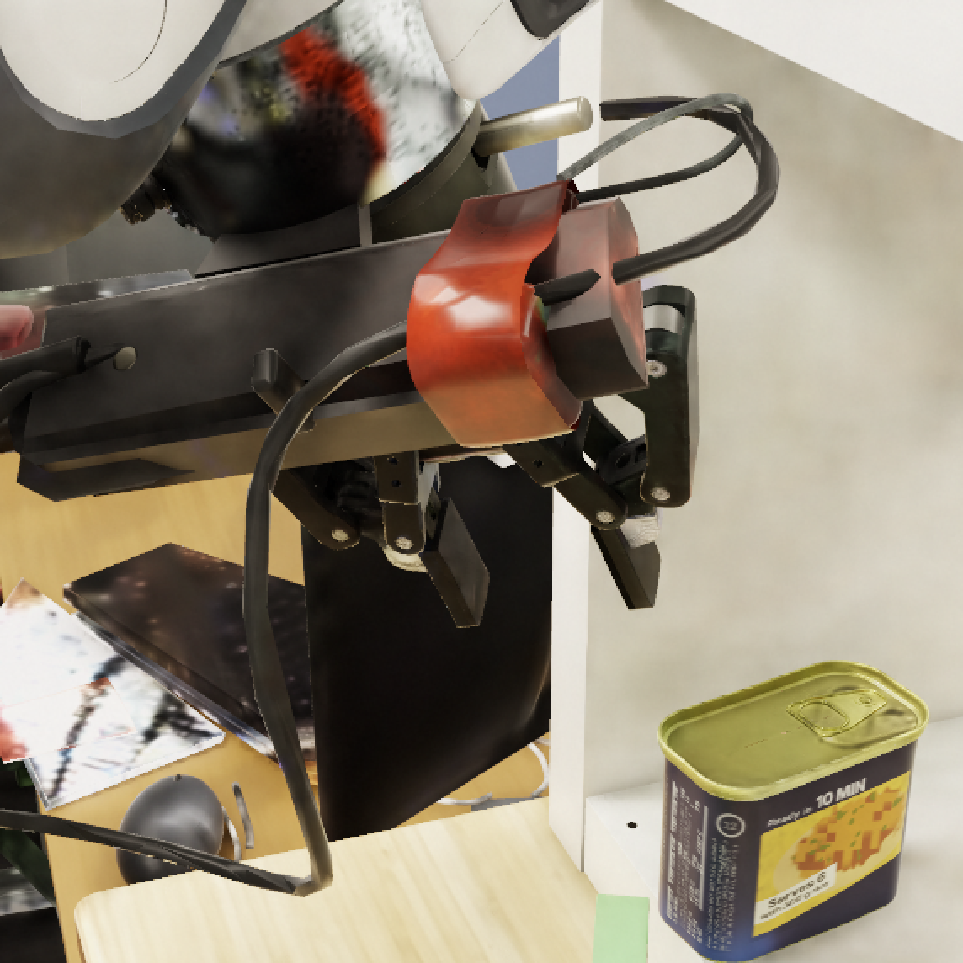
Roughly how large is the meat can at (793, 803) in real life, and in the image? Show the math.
True span ≈ 10.2 cm
Edges: (792, 672), (795, 944)
Apparent span = √((795 − 792)² + (944 − 672)²) = 272 px
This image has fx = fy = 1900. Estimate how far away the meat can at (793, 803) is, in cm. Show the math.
Distance from the camera = focal length × true span ÷ apparent span = 1900 × 10.2 ÷ 272 = 71.2 cm
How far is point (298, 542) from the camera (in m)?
1.728
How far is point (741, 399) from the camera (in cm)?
73.0
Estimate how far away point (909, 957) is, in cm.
70.3
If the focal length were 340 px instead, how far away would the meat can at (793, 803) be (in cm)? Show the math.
Distance from the camera = focal length × true span ÷ apparent span = 340 × 10.2 ÷ 272 = 12.7 cm
